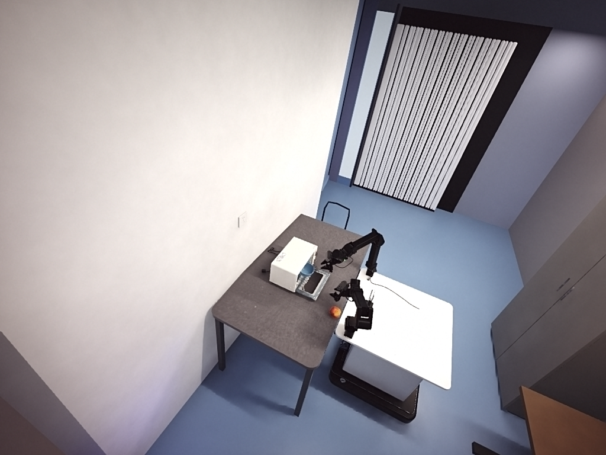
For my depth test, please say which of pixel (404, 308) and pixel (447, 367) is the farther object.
Pixel (404, 308).

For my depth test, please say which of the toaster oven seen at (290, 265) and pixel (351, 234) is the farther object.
Pixel (351, 234).

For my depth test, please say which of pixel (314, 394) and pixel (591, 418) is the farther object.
Pixel (314, 394).

